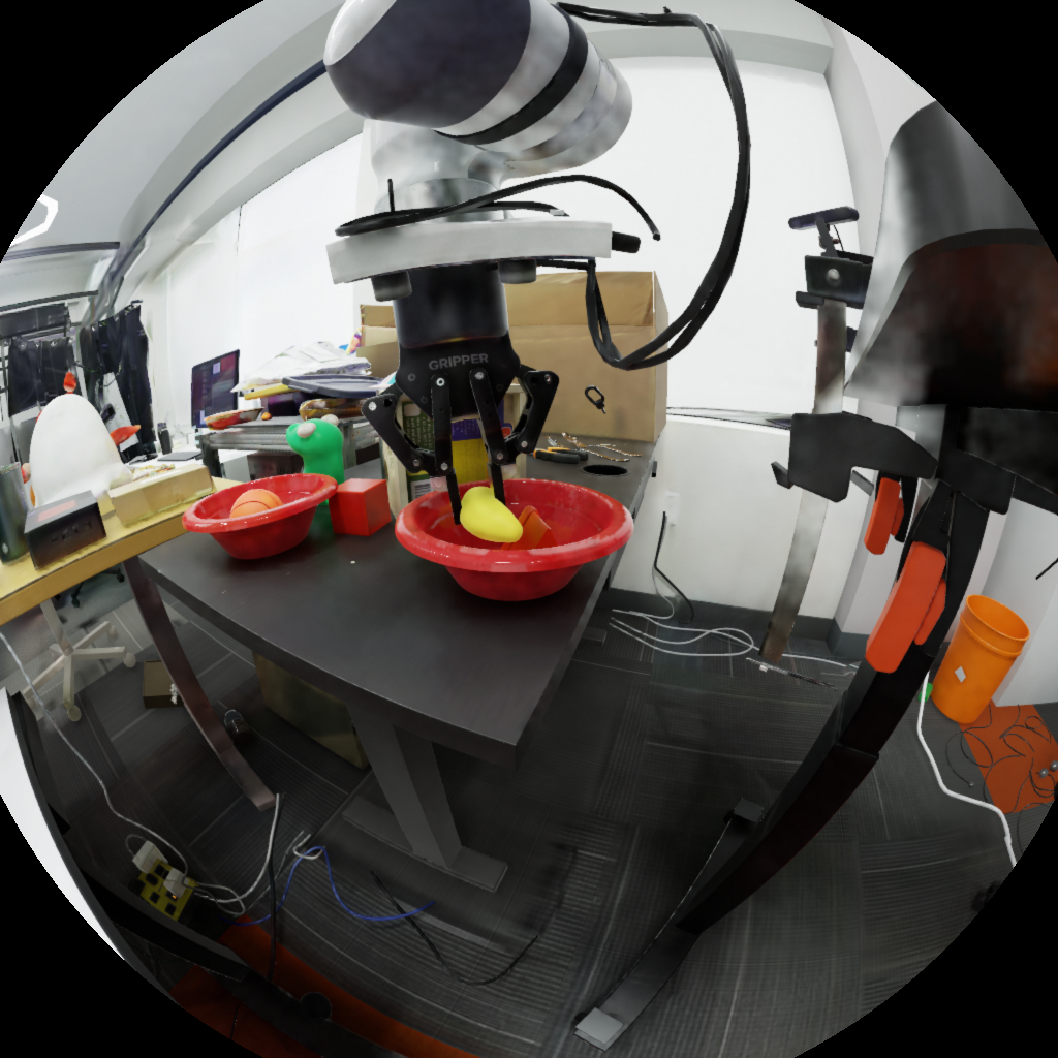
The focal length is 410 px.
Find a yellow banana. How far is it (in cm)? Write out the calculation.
Location: (483, 517)
Edge pixels: (472, 533), (504, 505)
Span in pixels = √((504 - 472)² + (533 - 505)²) = 43 px
Real span ≈ 2.8 cm
Depth = focal length × real span / span in pixels = 410 × 2.8 / 43 = 26.7 cm
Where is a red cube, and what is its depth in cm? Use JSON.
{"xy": [359, 504], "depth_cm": 37.5}
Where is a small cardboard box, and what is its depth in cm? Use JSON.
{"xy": [198, 481], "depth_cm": 44.0}
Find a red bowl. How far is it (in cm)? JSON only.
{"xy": [284, 520], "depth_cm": 32.5}
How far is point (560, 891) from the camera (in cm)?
58.6
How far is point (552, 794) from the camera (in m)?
0.826
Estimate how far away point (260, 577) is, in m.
0.303
